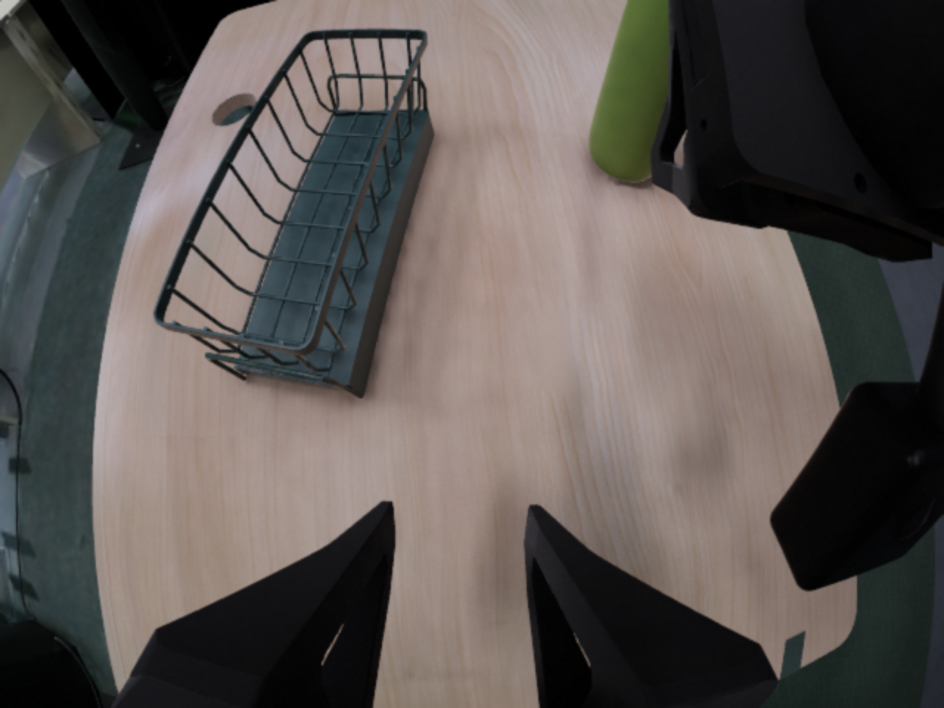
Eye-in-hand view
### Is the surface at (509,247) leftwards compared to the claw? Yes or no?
no

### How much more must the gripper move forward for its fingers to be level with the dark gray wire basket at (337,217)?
0.211 meters

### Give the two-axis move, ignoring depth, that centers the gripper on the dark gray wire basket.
left by 0.090 meters and up by 0.074 meters

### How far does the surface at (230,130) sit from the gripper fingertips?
0.413 meters

